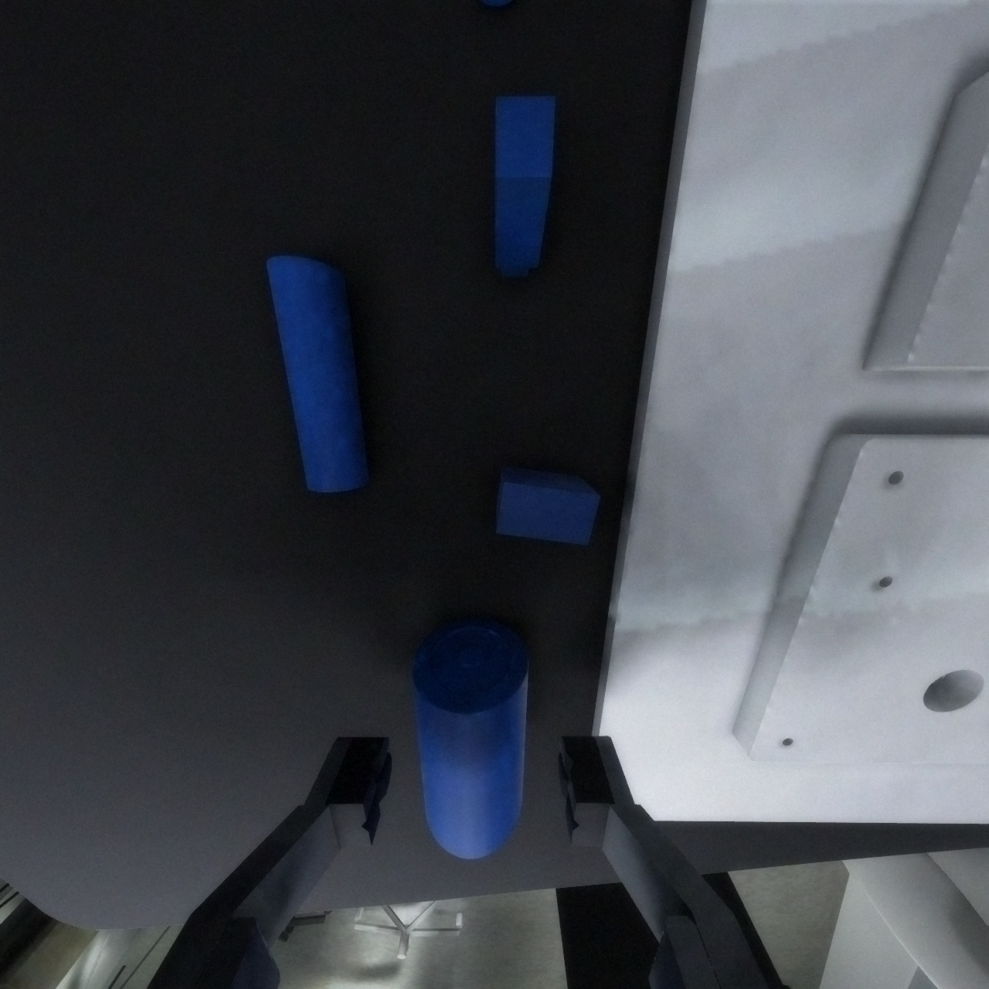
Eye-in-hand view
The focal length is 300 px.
Forward distance along the tool axis, fingertips to point (729, 481) (centimeters)? Answer in a sentence.
Depth-wise, along the approach, point (729, 481) lies in front of the fingers by 1.2 centimetres.

sideways offset point (494, 882) vs gripper
Use centimeters. Answer in a sentence.
Seen from the wrist camera, point (494, 882) is offset from the fingertips by 0.6 centimetres to the right.

What move in the gripper's own frame would carry the fingertips to point (909, 209) (centimeters)? Answer in a sentence.
To bring the fingertips to point (909, 209), the gripper must move 9.4 centimetres to the right, 14.2 centimetres up and 1.2 centimetres forward.

To line the hand up with point (729, 481), how far left or right, and how far up or down (centimeters)? Answer in a sentence.
Relative to where the gripper currently aims, point (729, 481) lies 7.0 centimetres to the right and 8.3 centimetres up.

Along the gripper's own up/down axis, how far is point (494, 882) from the gripper's pointing line (centimeters)? Answer in a sentence.
To line the gripper up with point (494, 882) in its own frame, it must move 12.6 centimetres down.

Estimate how much forward motion is left before the fingertips draw level with point (494, 882). Use centimeters. Answer in a sentence.
The forward offset of point (494, 882) from the gripper's fingertips along the gripper's axis is 1.9 centimetres.

